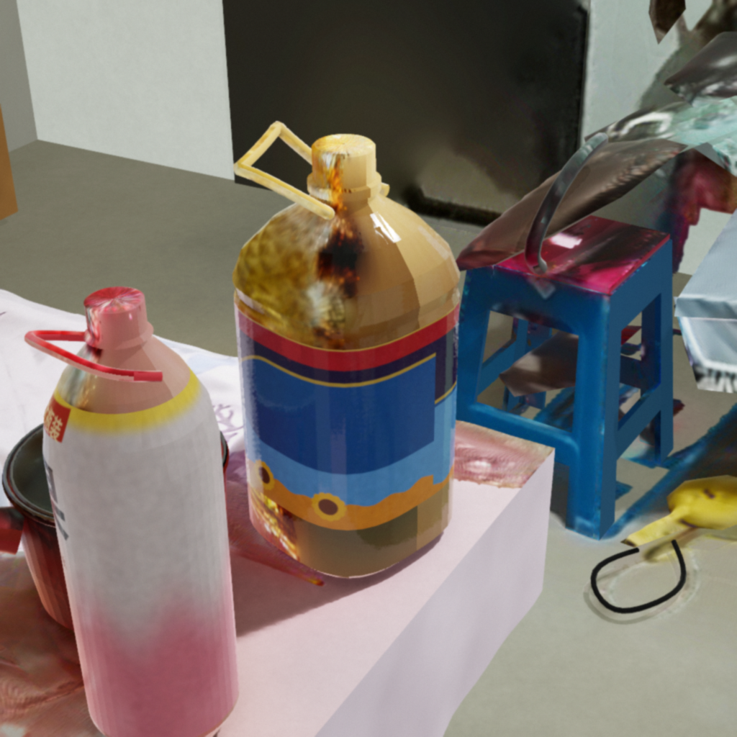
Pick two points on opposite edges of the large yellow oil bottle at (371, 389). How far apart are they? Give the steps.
Actual size ≈ 16.6 cm
Opposite edges: (240, 391), (456, 389)
Size in the image = √((456 - 240)² + (391 - 389)²) = 216 px
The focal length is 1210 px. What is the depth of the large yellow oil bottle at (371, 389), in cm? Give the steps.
Distance = focal length · actual size / size in the image = 1210 · 16.6 / 216 = 93.0 cm
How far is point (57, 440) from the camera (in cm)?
68.6
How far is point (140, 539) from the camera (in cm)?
70.0
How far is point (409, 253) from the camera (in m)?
0.858
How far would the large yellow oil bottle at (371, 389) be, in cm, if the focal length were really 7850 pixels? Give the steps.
Distance = focal length · actual size / size in the image = 7850 · 16.6 / 216 = 603.3 cm
